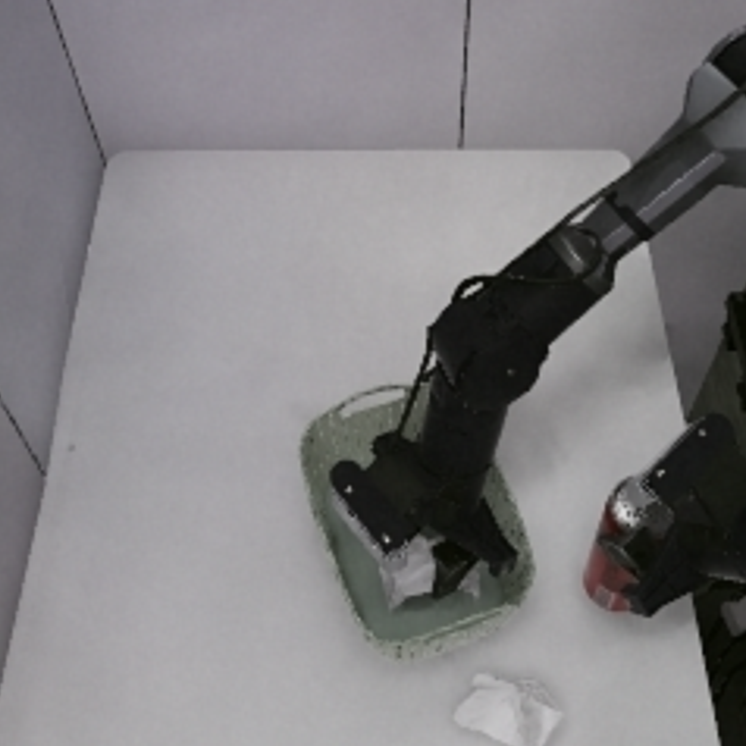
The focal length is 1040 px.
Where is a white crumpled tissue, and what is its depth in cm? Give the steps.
Pixel: (512, 703)
Edge pixels: (477, 692), (552, 730)
Size in pixels = √((552 − 477)² + (730 − 692)²) = 84 px
True size ≈ 6.5 cm
Depth = focal length × true size / size in pixels = 1040 × 6.5 / 84 = 80.5 cm
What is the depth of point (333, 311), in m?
1.051
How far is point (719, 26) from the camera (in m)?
1.068
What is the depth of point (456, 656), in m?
0.850
